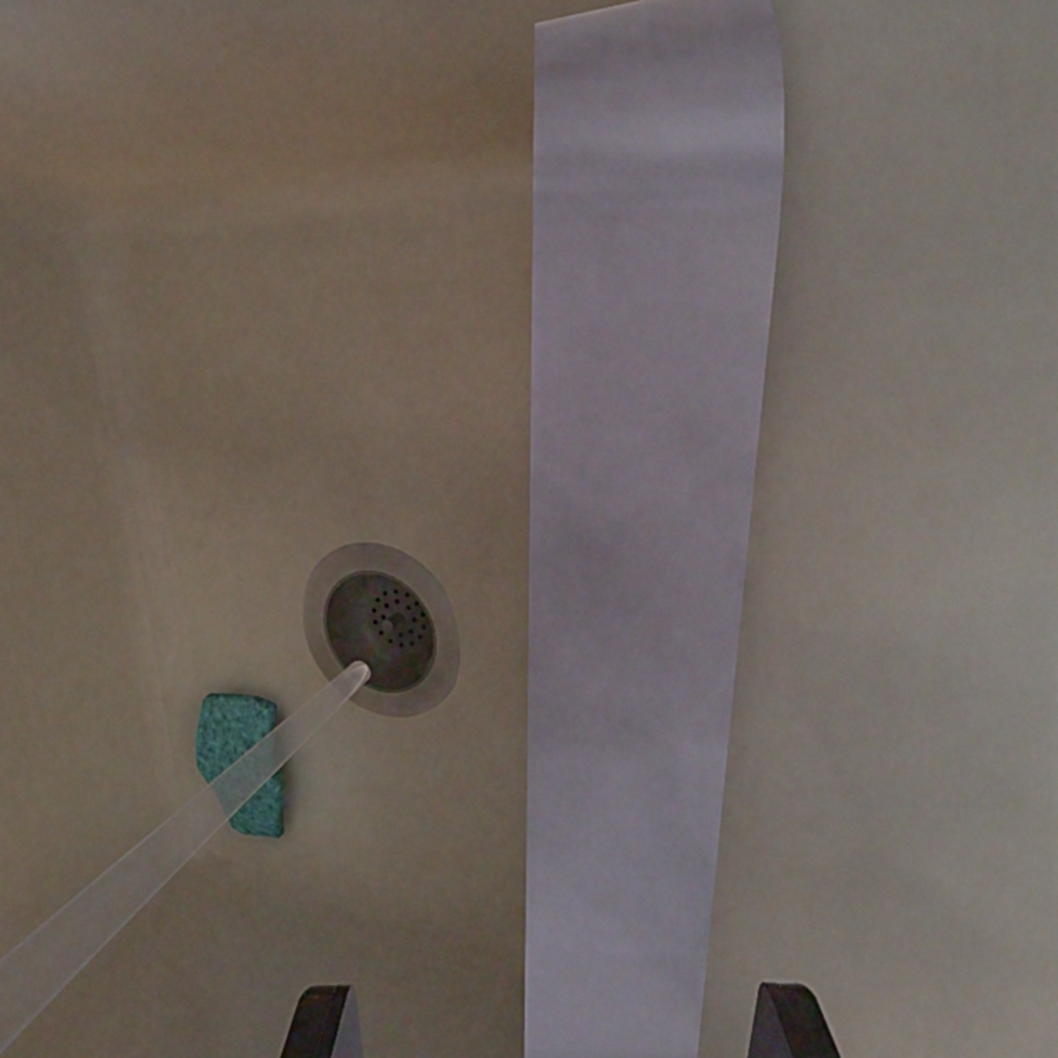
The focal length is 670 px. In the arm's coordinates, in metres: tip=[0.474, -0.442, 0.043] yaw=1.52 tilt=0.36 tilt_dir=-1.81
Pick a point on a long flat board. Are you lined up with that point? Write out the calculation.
Long flat board: at (704, 106)
Going straight down, the gripper lands at: (570, 949)
Error right in the picture ≈ 0.013 m
Error up in the picture ≈ 0.122 m
Picture right, in the arm's axes = (cos(yaw), sin(yaw)) = (cos(1.52), sin(1.52)) = (0.051, 0.999)
Picture up, in the arm's axes = (-sin(yaw), cos(yaw)) = (-0.999, 0.051)
Move = error right × picture right + error up × picture up = 0.013 × (0.051, 0.999) + 0.122 × (-0.999, 0.051) = (-0.121, 0.019) m
Goal = tip + move = (0.474, -0.442) + (-0.121, 0.019) = (0.353, -0.423) m
Length of the move = √((-0.121)² + 0.019²) = 0.122 m
Lined up (within 0.02 m)? 0.122 ≥ 0.02, so no
